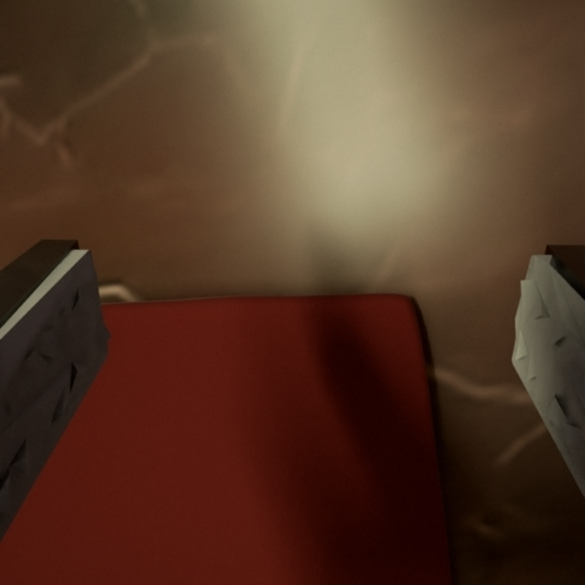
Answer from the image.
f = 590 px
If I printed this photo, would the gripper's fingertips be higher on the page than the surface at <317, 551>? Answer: Yes.
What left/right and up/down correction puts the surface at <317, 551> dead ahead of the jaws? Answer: 0 centimeters right, then 10 centimeters down.
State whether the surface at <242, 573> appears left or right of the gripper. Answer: Left.
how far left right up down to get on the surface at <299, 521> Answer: 0 centimeters left, then 9 centimeters down.
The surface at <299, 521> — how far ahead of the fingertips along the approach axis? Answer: 5 centimeters.
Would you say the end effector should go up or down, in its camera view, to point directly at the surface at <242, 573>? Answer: Down.
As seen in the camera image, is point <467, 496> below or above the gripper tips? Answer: Below.
